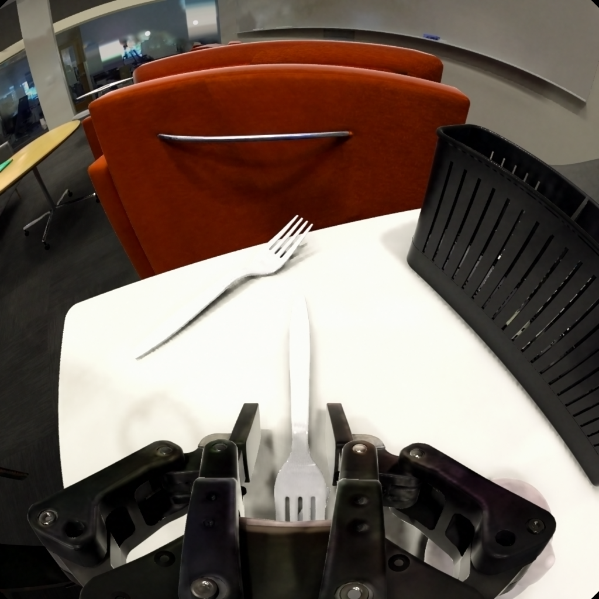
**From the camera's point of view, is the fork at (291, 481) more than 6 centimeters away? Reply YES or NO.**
YES.

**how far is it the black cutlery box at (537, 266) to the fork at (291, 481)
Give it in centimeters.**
16.9 centimeters.

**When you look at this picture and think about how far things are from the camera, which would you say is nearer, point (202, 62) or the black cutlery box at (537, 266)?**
The black cutlery box at (537, 266).

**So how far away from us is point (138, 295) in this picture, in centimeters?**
20.3 centimeters.

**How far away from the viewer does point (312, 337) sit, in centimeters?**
18.1 centimeters.

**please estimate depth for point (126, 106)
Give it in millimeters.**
378 millimeters.

